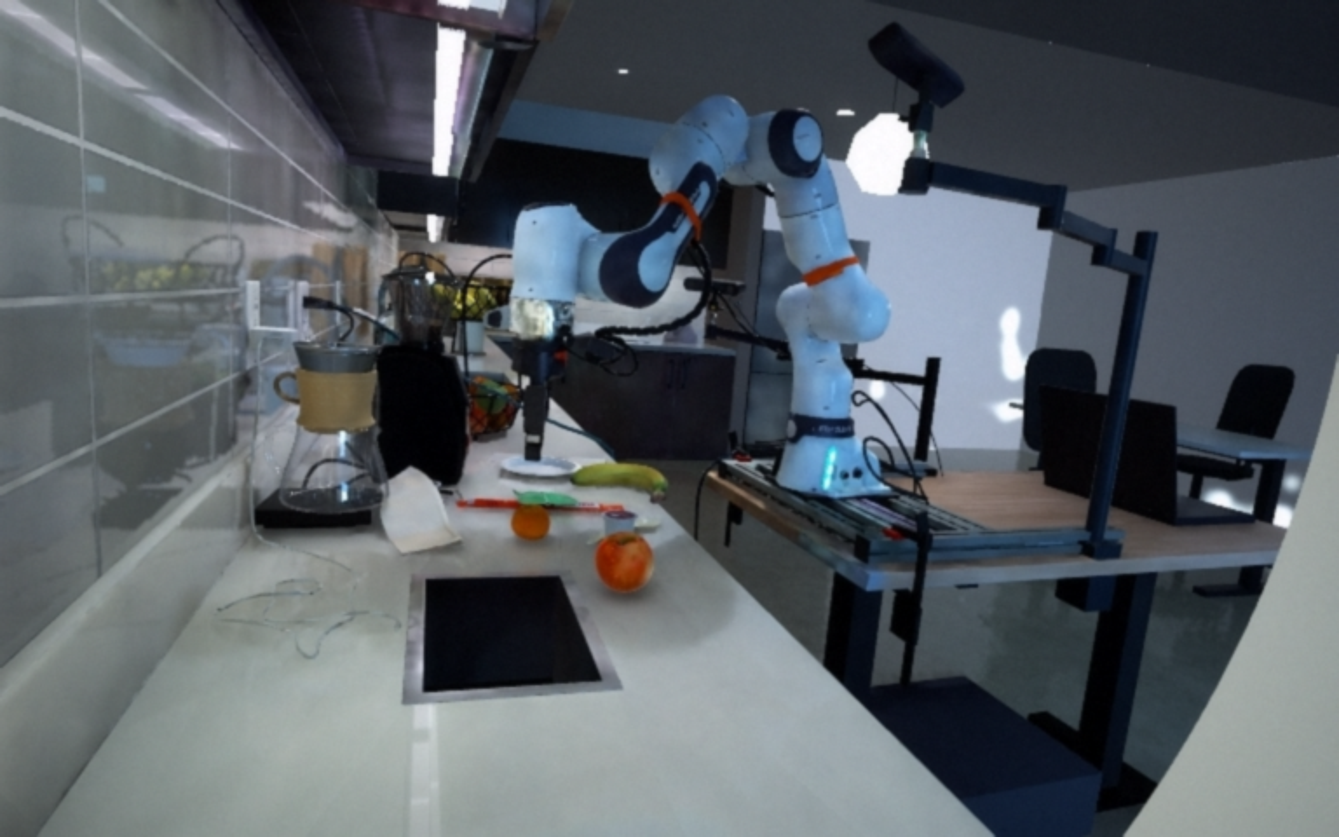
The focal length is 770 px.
estimated width of the red yellow apple at (628, 555) - 6.7 centimeters.
estimated width of the glass coffee carafe at (318, 478) - 10.8 centimeters.
est. distance the red yellow apple at (628, 555) to the small white plate at (564, 468) - 64.0 centimeters.
